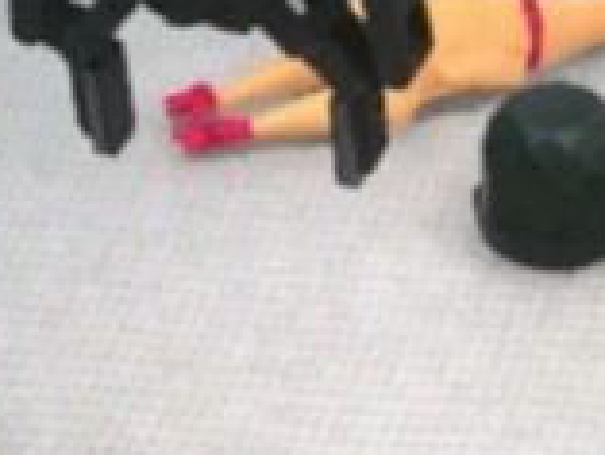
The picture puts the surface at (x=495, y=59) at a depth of one hundred sixty-eight centimetres.
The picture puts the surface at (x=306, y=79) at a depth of one hundred seventy centimetres.
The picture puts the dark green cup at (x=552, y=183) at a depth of one hundred fifty-four centimetres.
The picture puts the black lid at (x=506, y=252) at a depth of one hundred fifty-seven centimetres.
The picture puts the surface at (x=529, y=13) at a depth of one hundred seventy centimetres.
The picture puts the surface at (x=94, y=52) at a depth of one hundred twelve centimetres.
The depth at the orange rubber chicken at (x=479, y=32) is one hundred sixty-eight centimetres.
